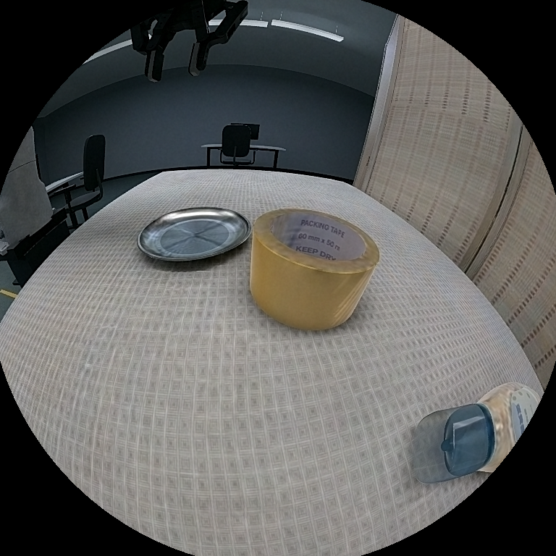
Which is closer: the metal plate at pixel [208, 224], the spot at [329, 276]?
spot at [329, 276]
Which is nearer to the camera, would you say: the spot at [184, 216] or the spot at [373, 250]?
spot at [373, 250]
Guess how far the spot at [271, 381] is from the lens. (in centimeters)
10.7
